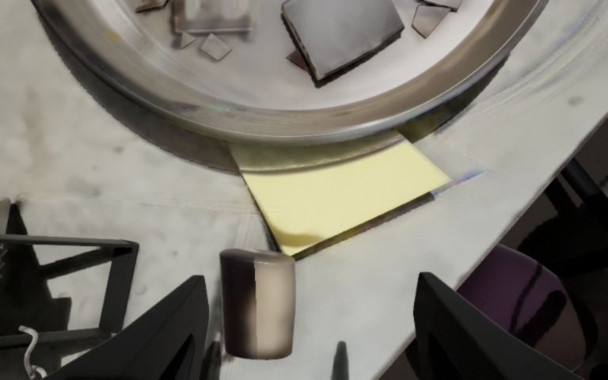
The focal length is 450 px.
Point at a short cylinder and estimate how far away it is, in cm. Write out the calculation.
Pixel: (267, 321)
Edges: (257, 249), (257, 360)
Apparent span = 360 - 249 = 111 px
Real span ≈ 4.5 cm
Distance = focal length · real span / apparent span = 450 · 4.5 / 111 = 18.2 cm
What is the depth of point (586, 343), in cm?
62.9
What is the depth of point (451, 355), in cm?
8.6
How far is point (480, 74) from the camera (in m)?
0.179
